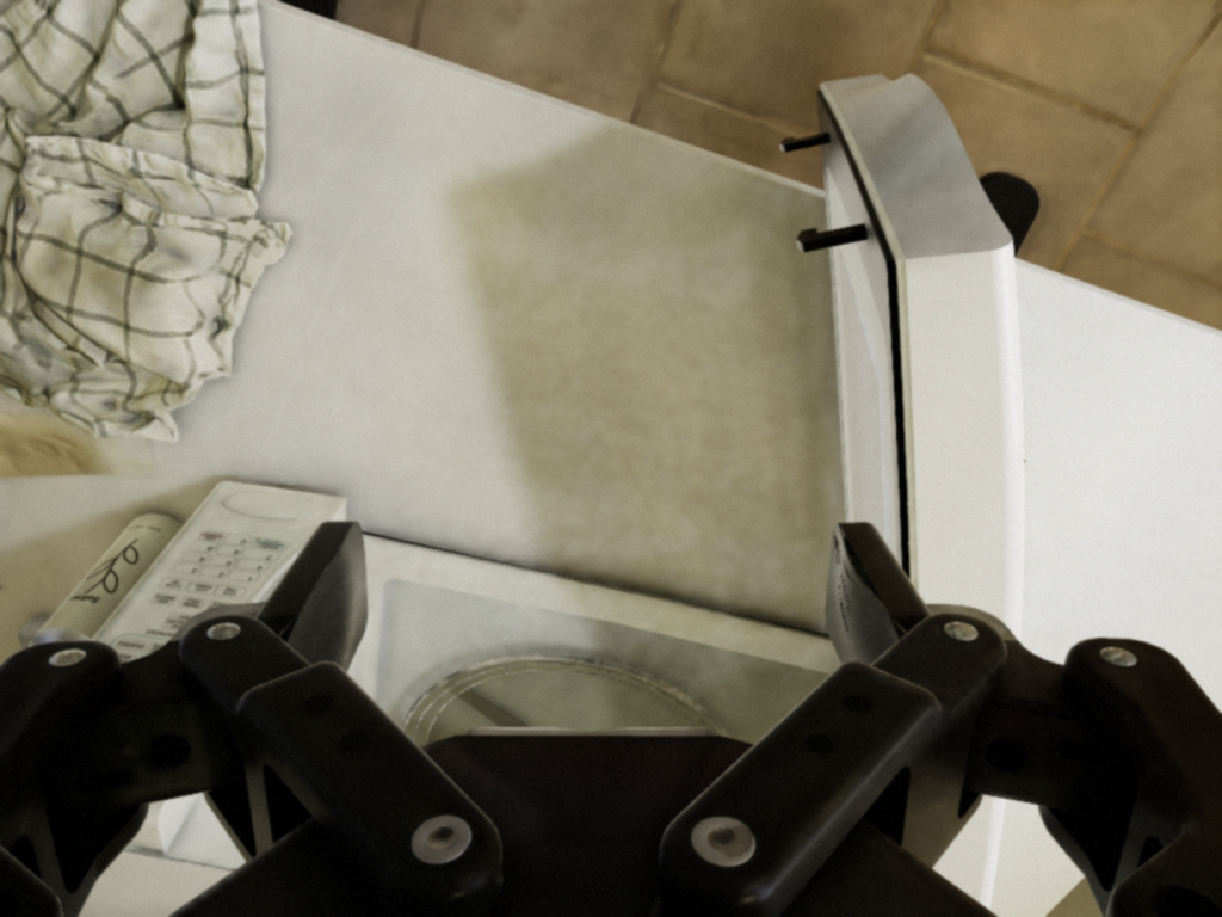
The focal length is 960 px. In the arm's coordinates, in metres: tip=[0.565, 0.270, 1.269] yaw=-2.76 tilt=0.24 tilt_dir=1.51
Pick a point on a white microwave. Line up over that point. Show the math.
White microwave: at (909, 407)
Where the gripper would land: above the image
Error right in the image ≈ 0.089 m
Error up in the image ≈ -0.046 m
Image right, in the arm's axes = (cos(yaw), sin(yaw)) = (cos(-2.76), sin(-2.76)) = (-0.928, -0.372)
Image up, in the arm's axes = (-sin(yaw), cos(yaw)) = (0.372, -0.928)
Move = error right * image right + error up * image up = 0.089 * (-0.928, -0.372) + (-0.046) * (0.372, -0.928) = (-0.100, 0.010) m
Goal = tip + move = (0.565, 0.270) + (-0.100, 0.010) = (0.465, 0.280) m
Distance to move = sqrt((-0.100)^2 + 0.010^2) = 0.100 m
Lined up to begin with (within 0.02 m)? 0.100 >= 0.02, so no
